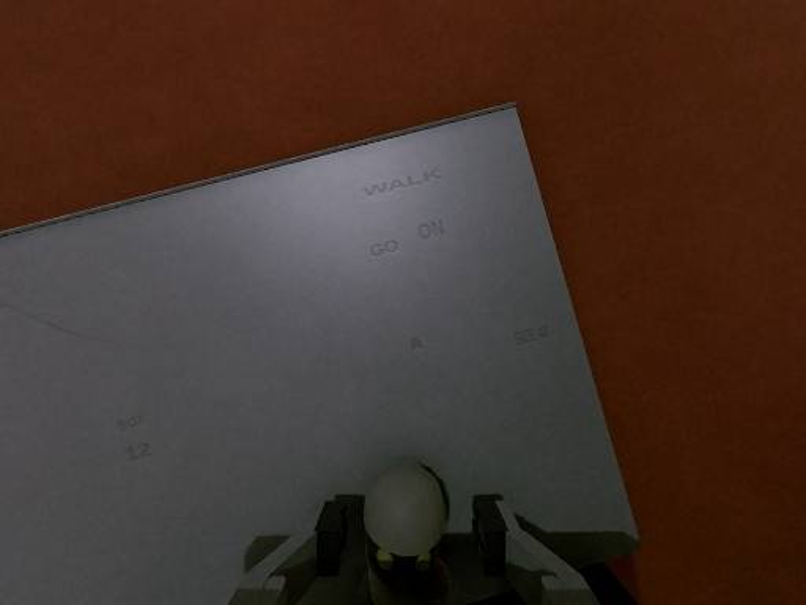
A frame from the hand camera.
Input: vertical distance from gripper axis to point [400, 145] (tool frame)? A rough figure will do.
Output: You need 18cm up.
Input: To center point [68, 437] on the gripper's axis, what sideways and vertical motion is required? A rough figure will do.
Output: Shift 17cm to the left and 3cm up.
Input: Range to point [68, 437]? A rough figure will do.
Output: 12cm or so.
